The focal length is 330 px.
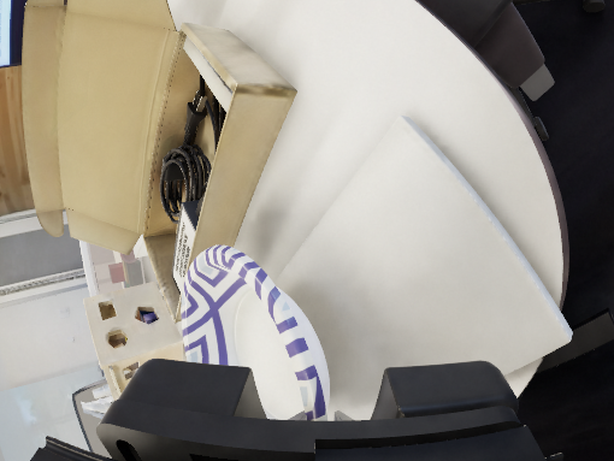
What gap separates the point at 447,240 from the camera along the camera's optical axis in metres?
0.125

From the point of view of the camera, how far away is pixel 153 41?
0.227 m

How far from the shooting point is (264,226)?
9.50 inches

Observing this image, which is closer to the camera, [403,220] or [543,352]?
[543,352]

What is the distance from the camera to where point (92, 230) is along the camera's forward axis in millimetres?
363

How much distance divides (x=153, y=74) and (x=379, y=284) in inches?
9.92

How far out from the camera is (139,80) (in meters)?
0.249

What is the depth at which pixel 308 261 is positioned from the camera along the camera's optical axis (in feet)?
0.636

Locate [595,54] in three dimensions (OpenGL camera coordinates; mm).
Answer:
(666, 427, -488)

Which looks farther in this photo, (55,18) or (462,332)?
(55,18)

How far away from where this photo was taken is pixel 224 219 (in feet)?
0.803

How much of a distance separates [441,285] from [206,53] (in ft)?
0.625

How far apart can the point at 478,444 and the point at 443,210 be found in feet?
0.343

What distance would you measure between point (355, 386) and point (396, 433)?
0.530 ft

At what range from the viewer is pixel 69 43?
0.216m

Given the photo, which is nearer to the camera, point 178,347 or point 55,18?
point 55,18

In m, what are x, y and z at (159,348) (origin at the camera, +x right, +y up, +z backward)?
(-0.229, -0.179, -0.455)
